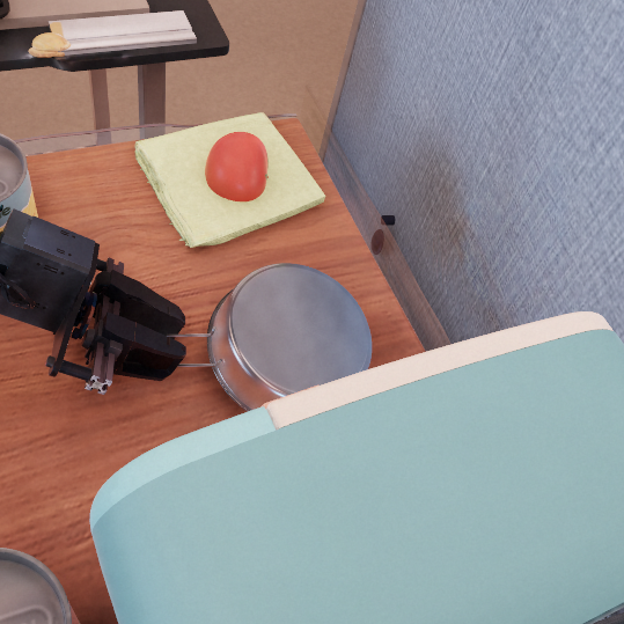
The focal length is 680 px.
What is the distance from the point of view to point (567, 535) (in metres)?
0.227

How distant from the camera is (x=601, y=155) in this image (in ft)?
1.232

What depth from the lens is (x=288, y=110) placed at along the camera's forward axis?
1635mm

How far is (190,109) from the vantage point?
5.167ft

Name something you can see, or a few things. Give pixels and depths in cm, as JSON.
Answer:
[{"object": "red tomato", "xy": [235, 164], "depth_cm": 46.2}, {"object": "green folded cloth", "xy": [176, 171], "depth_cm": 47.9}]

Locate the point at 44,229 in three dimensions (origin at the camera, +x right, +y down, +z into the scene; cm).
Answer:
(-13.0, -4.0, 32.7)

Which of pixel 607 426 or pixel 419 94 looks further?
pixel 419 94

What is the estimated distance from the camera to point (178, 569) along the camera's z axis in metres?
0.201

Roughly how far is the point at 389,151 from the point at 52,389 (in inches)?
17.42

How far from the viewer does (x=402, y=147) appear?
2.178 ft

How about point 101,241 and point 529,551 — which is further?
point 101,241

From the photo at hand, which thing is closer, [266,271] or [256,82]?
[266,271]

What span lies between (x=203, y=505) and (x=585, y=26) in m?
0.340

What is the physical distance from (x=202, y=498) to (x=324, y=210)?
316mm

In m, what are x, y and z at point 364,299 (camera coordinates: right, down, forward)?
(0.035, -0.009, 0.457)

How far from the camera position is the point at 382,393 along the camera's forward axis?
0.244 m

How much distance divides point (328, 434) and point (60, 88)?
5.023 feet

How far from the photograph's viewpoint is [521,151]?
45.4cm
